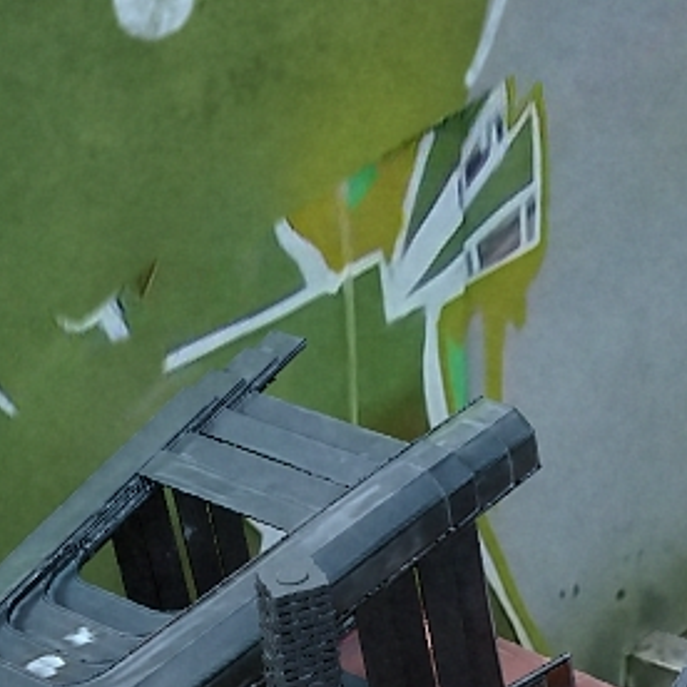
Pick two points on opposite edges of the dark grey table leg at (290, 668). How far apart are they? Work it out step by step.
Actual span ≈ 6.8 cm
Edges: (263, 671), (340, 663)
Apparent span = √((340 - 263)² + (671 - 663)²) = 77 px
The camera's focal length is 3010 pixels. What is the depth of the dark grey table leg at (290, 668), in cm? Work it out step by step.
Distance = focal length × actual span / apparent span = 3010 × 6.8 / 77 = 265.8 cm
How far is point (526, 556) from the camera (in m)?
4.032
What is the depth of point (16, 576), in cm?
281.6
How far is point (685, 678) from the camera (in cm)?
237.9
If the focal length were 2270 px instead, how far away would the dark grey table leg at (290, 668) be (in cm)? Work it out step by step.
Distance = focal length × actual span / apparent span = 2270 × 6.8 / 77 = 200.5 cm
